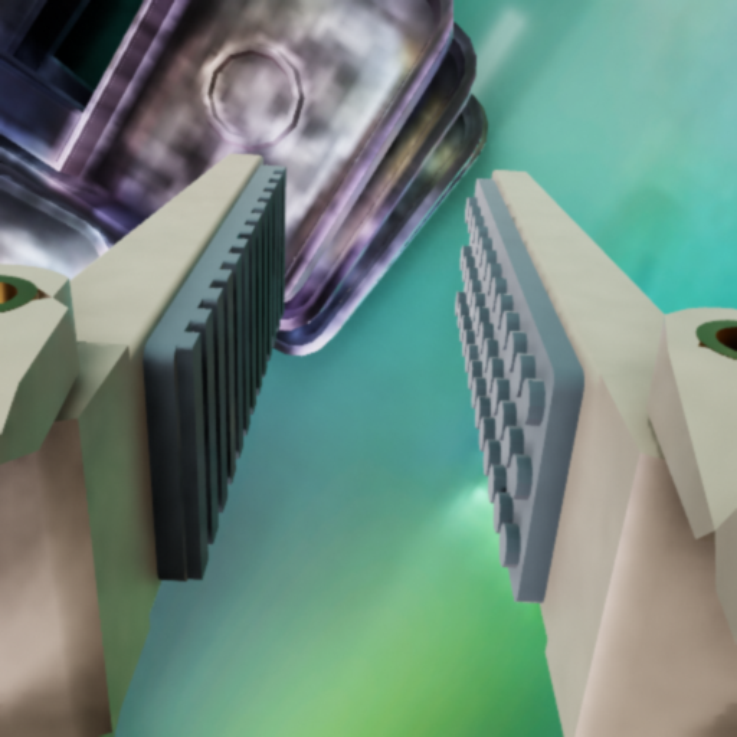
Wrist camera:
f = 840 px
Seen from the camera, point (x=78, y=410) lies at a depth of 0.042 meters.
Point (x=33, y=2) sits 0.145 meters from the camera.
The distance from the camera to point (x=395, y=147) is 0.137 meters.
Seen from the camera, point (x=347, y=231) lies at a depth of 0.140 meters.
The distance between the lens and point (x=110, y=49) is 0.170 meters.
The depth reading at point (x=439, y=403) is 0.176 meters.
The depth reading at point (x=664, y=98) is 0.162 meters.
